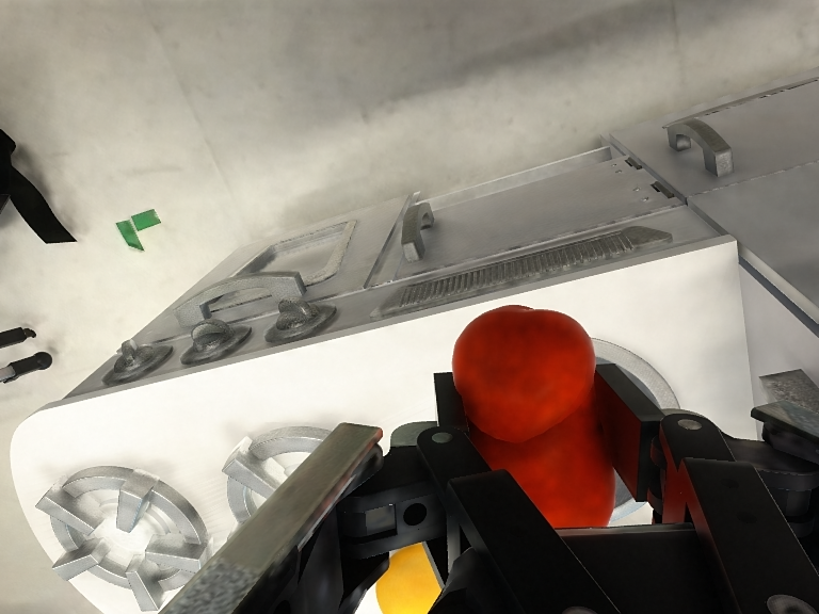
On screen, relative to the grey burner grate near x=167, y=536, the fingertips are higher.
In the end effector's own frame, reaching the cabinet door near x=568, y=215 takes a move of 9.4 centimeters to the right, 1.8 centimeters up and 30.0 centimeters forward.
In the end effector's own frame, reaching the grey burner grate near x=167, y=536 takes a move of 23.1 centimeters to the left, 23.6 centimeters down and 23.7 centimeters forward.
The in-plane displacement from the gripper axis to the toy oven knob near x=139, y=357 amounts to 25.3 centimeters to the left and 9.4 centimeters down.
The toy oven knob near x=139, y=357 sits 38.5 centimeters from the gripper's fingertips.
